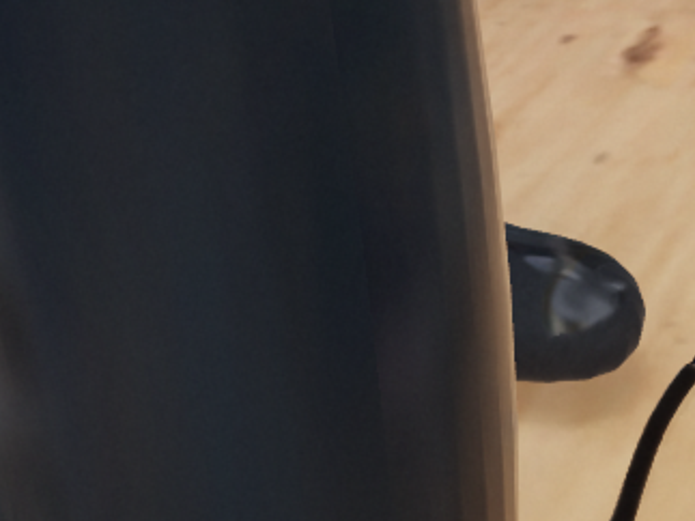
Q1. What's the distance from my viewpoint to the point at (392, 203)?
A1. 216 mm

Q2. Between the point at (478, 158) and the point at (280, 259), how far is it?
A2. 31 mm

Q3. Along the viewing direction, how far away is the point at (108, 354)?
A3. 218 mm

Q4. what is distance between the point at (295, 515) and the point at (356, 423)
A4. 14 mm

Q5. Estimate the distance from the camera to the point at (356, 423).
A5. 226 mm

